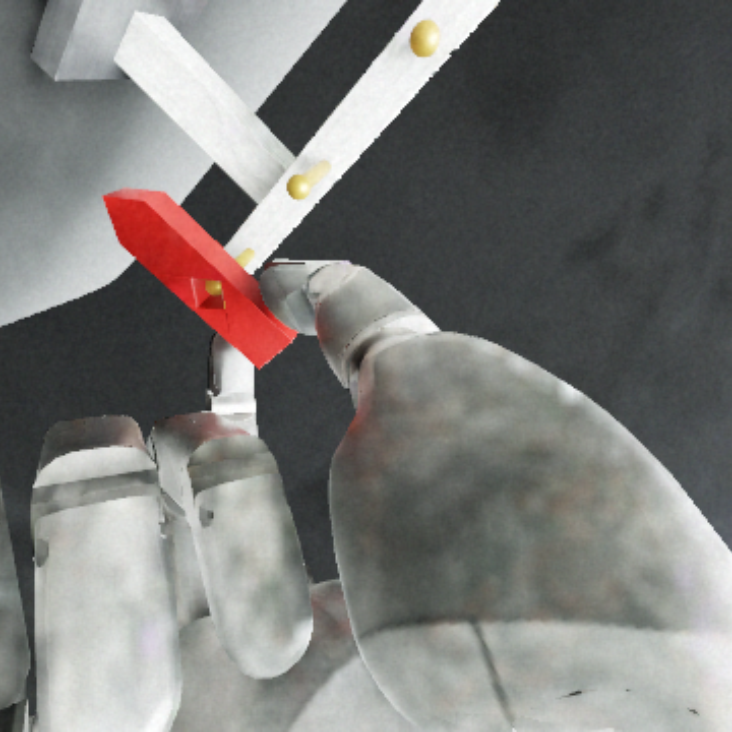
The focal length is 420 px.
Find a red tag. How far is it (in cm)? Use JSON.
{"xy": [179, 253], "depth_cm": 12.0}
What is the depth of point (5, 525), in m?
0.074
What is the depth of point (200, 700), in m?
0.062
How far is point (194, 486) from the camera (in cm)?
6.6
